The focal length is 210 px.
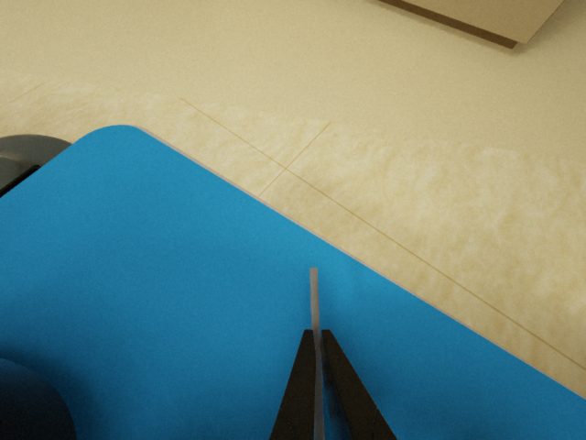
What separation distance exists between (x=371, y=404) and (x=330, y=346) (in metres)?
0.02

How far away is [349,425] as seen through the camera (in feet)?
0.20

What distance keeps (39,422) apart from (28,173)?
1.535 ft

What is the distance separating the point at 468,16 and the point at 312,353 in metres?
1.07

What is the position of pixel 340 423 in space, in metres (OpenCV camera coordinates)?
(0.015, 0.067, 0.069)

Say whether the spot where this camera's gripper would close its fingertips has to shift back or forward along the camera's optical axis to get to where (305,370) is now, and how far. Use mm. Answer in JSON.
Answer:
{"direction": "back", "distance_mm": 23}

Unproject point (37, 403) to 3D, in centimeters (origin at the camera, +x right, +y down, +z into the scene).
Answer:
(-13.1, 9.4, 10.8)

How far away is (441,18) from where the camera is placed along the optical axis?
2.486ft

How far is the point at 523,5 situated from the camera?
1.955 feet

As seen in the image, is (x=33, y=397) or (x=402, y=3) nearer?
(x=33, y=397)

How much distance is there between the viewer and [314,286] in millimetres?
109

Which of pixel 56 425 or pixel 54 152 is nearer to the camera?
pixel 56 425

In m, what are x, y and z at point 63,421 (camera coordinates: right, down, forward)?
(-0.123, 0.108, 0.113)

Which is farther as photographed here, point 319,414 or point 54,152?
point 54,152

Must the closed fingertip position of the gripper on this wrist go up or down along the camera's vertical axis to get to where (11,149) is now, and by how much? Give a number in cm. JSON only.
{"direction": "up", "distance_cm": 22.6}

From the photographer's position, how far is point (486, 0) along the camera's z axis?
2.063 ft

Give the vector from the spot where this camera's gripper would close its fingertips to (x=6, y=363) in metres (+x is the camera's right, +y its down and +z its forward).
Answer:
(-0.178, 0.029, 0.023)

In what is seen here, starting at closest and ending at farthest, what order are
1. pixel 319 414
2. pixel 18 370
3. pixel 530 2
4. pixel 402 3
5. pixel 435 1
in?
pixel 319 414
pixel 18 370
pixel 530 2
pixel 435 1
pixel 402 3

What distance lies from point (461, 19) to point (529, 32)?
192 millimetres

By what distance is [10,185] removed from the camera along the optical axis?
360 mm

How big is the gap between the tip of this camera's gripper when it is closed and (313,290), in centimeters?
2.1

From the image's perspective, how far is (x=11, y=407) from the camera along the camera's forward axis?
0.321 ft

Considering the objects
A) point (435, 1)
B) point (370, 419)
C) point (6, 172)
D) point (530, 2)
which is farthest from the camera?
point (435, 1)

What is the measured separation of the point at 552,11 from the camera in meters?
0.57

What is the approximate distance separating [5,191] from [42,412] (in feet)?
1.52

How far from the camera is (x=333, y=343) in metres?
0.09

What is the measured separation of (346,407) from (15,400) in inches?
6.18
